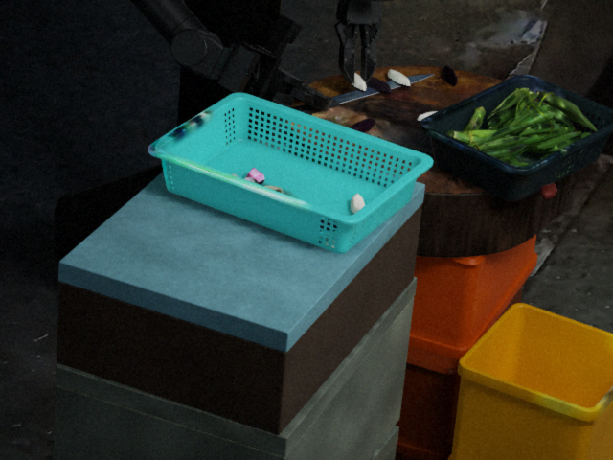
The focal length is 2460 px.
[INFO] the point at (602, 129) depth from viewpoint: 4.69 meters
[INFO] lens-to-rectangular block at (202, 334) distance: 4.08 meters
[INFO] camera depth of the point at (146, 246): 4.21 meters
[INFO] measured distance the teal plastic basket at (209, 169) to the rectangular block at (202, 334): 0.35 meters
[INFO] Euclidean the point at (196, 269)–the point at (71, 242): 1.43 meters
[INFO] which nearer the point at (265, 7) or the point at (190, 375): the point at (190, 375)
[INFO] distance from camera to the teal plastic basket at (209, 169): 4.29 meters
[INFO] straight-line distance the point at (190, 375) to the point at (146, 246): 0.24 meters
